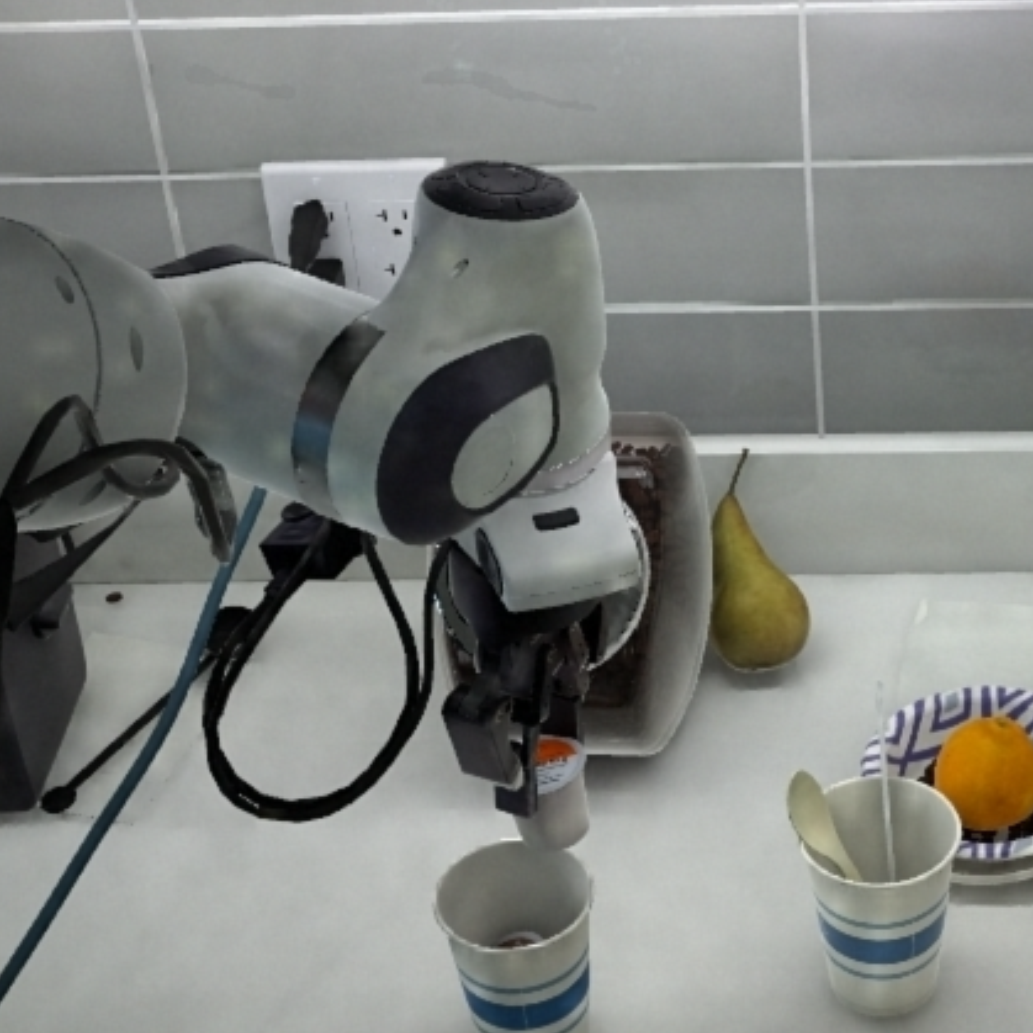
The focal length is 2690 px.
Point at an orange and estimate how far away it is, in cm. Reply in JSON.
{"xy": [1002, 787], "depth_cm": 156.9}
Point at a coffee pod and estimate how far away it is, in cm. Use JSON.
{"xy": [565, 800], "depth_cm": 138.4}
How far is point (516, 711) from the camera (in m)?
1.334
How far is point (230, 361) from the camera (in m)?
1.151
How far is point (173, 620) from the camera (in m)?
1.816
